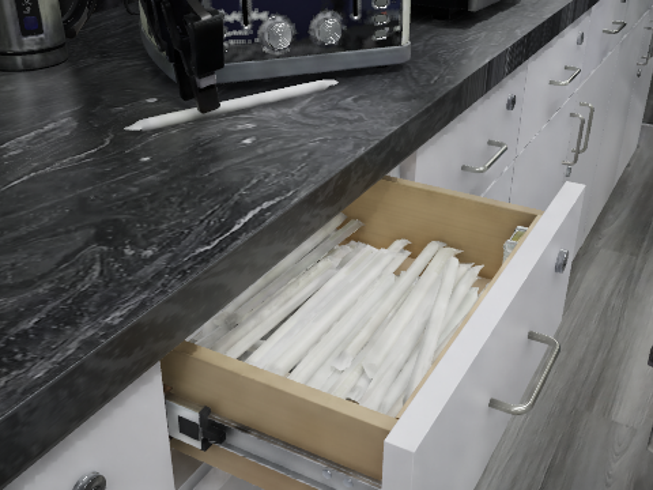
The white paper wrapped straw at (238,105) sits 78 cm from the camera.
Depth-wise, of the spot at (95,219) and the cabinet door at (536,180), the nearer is the spot at (95,219).
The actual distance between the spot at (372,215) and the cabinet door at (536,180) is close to 66 cm.
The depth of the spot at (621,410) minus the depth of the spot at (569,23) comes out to 41 cm.
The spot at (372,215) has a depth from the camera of 83 cm.
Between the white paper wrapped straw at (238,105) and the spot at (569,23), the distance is 73 cm.
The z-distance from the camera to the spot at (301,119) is 76 cm.
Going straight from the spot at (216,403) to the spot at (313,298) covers 18 cm.
